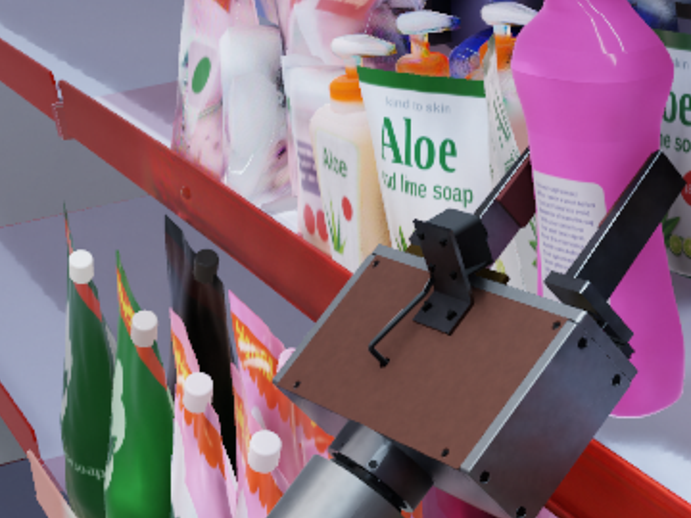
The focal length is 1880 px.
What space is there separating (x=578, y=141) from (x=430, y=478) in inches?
6.28

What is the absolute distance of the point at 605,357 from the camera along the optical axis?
2.507 ft

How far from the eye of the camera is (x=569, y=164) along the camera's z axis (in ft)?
2.704

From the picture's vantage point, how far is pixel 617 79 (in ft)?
2.595

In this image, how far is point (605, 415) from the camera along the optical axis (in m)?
0.770

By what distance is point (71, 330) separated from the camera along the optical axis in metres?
1.539

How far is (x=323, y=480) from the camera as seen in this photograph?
30.86 inches

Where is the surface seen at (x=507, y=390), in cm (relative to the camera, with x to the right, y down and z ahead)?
(6.5, 5.3, 75.2)

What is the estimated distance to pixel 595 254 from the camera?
79.4 cm

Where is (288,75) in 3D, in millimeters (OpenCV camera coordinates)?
(-34, -112, 1161)

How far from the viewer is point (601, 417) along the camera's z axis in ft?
2.524

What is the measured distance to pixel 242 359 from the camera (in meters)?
1.356

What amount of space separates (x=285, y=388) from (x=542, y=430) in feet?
0.472

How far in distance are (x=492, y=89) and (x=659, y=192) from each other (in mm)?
215

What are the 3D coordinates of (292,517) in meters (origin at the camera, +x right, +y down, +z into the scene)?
(-0.022, 0.107, 0.780)
